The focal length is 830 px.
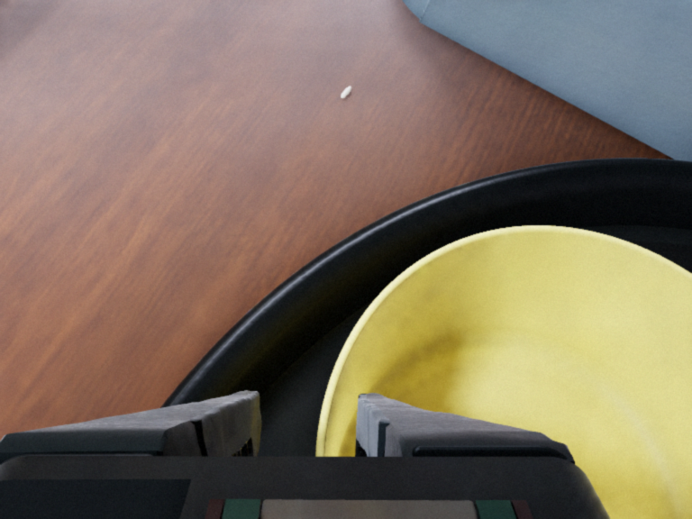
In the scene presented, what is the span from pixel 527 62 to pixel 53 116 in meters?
0.152

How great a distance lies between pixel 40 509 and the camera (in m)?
0.092

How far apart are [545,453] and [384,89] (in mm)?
189

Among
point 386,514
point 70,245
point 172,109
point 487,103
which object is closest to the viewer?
point 386,514

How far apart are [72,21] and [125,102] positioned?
33mm

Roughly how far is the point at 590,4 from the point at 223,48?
0.374ft

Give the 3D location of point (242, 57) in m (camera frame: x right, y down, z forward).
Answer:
(-0.033, -0.064, 0.263)

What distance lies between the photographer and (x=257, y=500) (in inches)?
3.39

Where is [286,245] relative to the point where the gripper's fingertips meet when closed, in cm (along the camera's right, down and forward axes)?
(-0.9, -3.8, 6.0)

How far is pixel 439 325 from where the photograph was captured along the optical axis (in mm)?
215

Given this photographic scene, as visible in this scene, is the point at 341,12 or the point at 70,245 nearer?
the point at 70,245

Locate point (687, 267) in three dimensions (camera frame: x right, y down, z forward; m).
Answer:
(0.108, 0.002, 0.261)

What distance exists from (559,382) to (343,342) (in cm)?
6.1

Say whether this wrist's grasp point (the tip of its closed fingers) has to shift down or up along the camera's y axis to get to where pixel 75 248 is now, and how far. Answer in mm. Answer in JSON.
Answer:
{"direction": "up", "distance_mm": 37}

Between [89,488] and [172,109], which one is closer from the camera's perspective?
[89,488]

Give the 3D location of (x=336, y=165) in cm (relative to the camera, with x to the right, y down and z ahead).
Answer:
(-0.3, -2.9, 25.3)

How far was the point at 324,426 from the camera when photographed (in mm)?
162

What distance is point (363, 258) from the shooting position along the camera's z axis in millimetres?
214

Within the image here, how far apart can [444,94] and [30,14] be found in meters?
0.132

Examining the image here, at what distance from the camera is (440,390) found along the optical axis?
22.1 cm

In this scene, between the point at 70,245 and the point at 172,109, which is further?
the point at 172,109

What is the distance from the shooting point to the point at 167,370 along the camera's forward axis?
0.702ft

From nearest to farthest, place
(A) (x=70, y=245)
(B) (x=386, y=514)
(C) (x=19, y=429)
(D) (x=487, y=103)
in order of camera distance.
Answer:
(B) (x=386, y=514) → (C) (x=19, y=429) → (A) (x=70, y=245) → (D) (x=487, y=103)

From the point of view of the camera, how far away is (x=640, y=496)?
220 millimetres

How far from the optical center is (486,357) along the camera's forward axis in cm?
22.8

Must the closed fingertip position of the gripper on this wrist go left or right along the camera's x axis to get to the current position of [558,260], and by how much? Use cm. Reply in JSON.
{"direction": "right", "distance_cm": 6.0}

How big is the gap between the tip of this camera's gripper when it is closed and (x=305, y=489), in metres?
0.088
